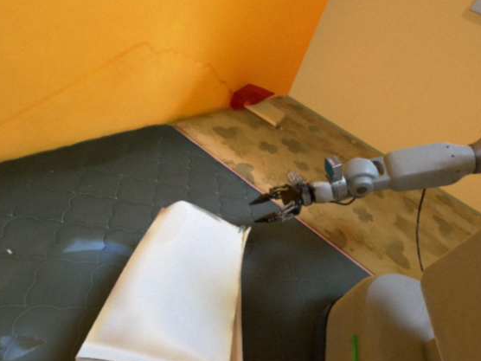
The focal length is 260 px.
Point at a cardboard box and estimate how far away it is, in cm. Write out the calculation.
Pixel: (175, 292)
Opposite edges: (105, 301), (241, 308)
Span in the image = √((241 − 105)² + (308 − 301)²) = 136 px
True span ≈ 21.4 cm
Depth = focal length × true span / span in the image = 260 × 21.4 / 136 = 40.9 cm
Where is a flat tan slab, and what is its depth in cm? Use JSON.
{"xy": [271, 115], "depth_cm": 162.4}
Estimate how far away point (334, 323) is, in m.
0.628
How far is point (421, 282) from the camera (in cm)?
38.4
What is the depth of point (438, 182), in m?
0.630
